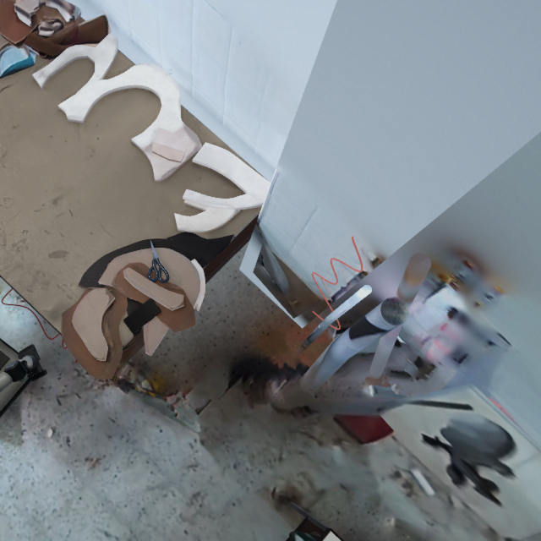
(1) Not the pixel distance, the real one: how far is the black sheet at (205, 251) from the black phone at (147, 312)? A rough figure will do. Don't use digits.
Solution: forty centimetres
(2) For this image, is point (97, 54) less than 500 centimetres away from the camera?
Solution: yes
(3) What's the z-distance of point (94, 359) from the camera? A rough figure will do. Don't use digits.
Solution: two hundred seventy-three centimetres
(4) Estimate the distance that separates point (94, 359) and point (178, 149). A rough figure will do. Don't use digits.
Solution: one hundred seven centimetres
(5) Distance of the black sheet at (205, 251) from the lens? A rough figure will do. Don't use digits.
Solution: two hundred ninety-two centimetres
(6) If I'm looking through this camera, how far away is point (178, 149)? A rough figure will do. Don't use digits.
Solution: two hundred ninety-nine centimetres
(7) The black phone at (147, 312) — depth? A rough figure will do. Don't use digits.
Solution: two hundred seventy-eight centimetres
